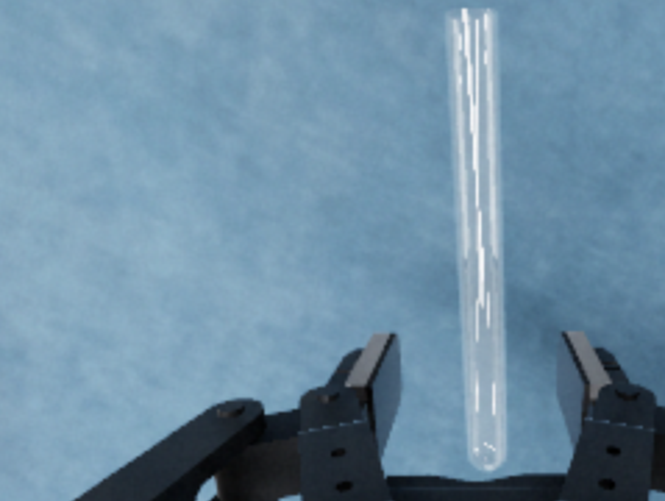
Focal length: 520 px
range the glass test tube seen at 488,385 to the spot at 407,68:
13.4 cm
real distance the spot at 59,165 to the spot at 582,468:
25.1 cm
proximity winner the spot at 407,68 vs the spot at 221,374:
the spot at 407,68
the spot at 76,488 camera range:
30.8 cm
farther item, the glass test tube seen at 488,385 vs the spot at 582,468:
the glass test tube seen at 488,385
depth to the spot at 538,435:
23.4 cm
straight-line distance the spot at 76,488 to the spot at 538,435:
24.2 cm
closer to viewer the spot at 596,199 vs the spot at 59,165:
the spot at 596,199
